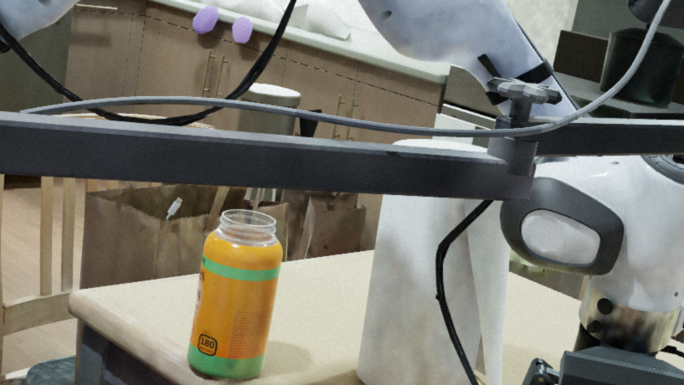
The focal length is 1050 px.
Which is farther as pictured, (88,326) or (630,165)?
(88,326)

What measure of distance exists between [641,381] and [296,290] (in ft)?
2.26

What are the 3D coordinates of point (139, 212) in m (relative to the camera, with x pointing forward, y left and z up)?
(1.557, 0.298, -0.029)

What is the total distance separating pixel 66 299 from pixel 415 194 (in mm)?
1459

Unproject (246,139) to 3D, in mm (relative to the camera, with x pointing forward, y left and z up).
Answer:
(519, 47, 26)

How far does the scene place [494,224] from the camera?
114.3cm

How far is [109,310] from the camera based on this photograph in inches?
52.32

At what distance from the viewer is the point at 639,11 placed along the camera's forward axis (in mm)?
743

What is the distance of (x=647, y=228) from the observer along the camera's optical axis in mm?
900

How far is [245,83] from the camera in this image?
3.035 feet

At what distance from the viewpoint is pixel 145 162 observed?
1.614 ft

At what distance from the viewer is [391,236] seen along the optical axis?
1173mm

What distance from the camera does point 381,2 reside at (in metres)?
0.90

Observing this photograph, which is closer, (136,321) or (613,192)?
(613,192)

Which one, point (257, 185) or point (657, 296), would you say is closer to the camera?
point (257, 185)

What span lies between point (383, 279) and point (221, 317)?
0.18 meters

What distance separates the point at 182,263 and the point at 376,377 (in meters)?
0.48
